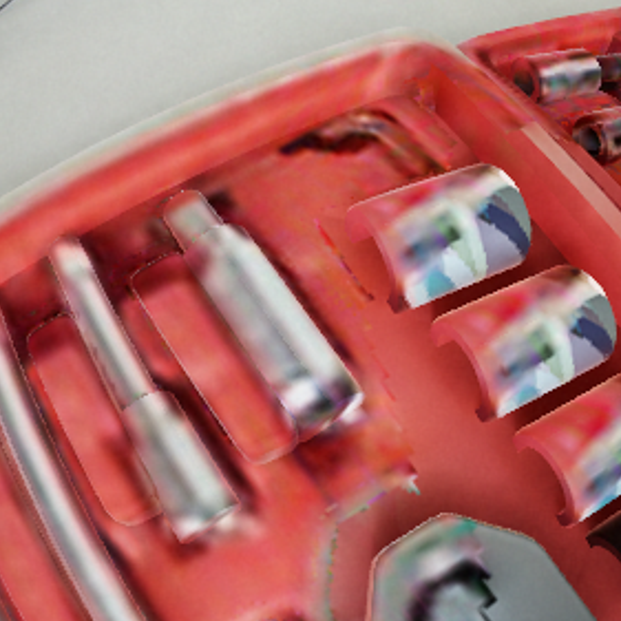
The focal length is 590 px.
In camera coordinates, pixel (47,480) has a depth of 73 mm.
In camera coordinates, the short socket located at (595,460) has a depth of 69 mm.
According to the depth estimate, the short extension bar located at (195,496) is 71 mm from the camera.
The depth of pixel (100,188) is 93 mm.
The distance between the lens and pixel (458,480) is 77 mm.
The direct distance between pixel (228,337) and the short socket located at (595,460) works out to 53 mm.
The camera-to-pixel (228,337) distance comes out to 81 mm.
